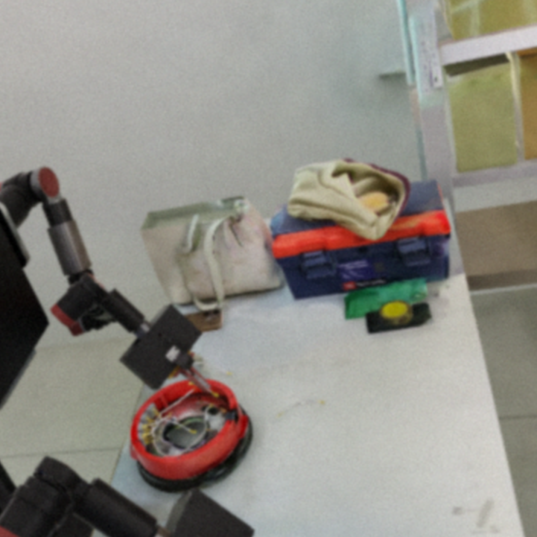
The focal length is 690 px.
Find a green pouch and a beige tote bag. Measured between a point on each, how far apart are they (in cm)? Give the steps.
Green pouch: at (388, 292), depth ≈ 157.6 cm
Beige tote bag: at (186, 238), depth ≈ 165.3 cm
Offset across the image ≈ 48.7 cm
Depth offset = 165.3 − 157.6 = 7.7 cm
Straight-line distance = √(offset across the image² + depth offset²) = √(48.7² + 7.7²) = 49.3 cm
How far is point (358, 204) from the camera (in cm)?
150.0
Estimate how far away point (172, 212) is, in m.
1.727
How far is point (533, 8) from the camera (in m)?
1.636
